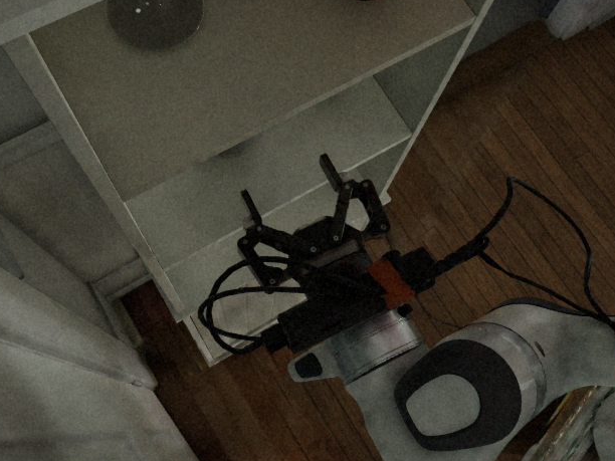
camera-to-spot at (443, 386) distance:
0.5 meters.
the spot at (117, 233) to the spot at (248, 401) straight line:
0.6 meters.
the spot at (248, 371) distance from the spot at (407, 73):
1.2 meters.
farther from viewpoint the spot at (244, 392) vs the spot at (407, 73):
The spot at (244, 392).
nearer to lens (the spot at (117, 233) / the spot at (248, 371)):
The spot at (117, 233).
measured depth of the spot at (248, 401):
1.8 meters.
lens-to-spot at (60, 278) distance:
1.3 meters.
